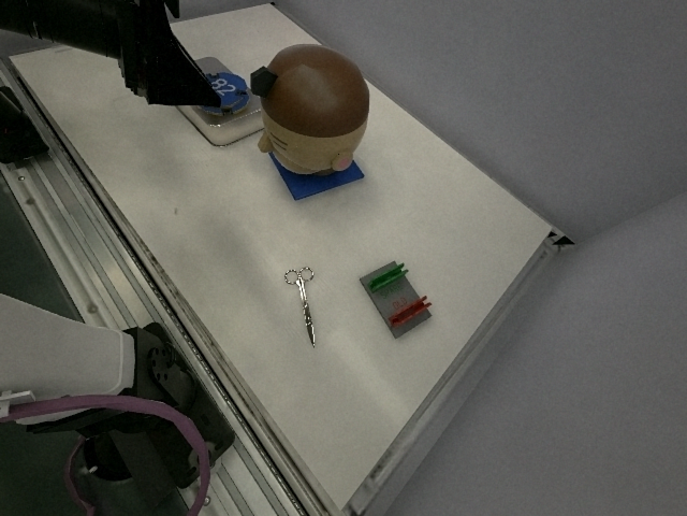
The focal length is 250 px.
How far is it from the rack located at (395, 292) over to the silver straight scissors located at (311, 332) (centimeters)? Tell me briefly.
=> ~16.3 cm
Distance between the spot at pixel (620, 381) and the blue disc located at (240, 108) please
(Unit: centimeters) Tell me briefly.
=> That's roughly 72.0 cm.
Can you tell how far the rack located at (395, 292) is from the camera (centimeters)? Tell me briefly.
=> Close to 45.4 cm.
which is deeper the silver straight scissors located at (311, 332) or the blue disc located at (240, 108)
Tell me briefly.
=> Probably the blue disc.
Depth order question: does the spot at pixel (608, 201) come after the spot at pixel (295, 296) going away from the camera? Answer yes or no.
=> yes
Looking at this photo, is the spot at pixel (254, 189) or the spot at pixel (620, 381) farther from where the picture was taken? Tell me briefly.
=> The spot at pixel (254, 189).
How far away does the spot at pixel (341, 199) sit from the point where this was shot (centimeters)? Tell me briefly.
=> Roughly 53.9 cm.
